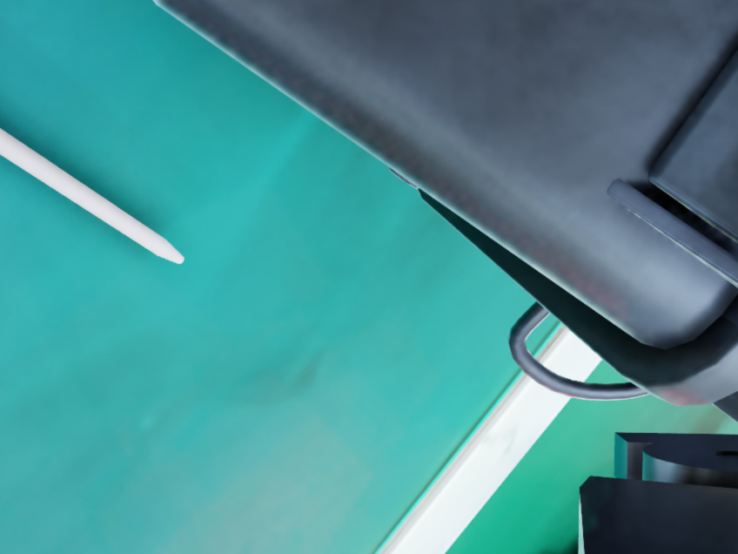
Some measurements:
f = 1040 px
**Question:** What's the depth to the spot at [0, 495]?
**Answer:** Roughly 8.9 inches.

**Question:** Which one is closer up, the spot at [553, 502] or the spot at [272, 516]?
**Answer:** The spot at [272, 516].

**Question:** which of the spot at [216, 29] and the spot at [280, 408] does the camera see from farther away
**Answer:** The spot at [280, 408].

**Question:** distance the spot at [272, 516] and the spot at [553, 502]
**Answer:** Roughly 7.9 inches.

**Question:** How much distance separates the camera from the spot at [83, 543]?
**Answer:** Roughly 10.1 inches.

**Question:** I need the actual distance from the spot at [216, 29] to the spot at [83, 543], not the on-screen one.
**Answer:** Roughly 7.6 inches.

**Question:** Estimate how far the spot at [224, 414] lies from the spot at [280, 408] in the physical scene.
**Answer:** Roughly 0.8 inches.

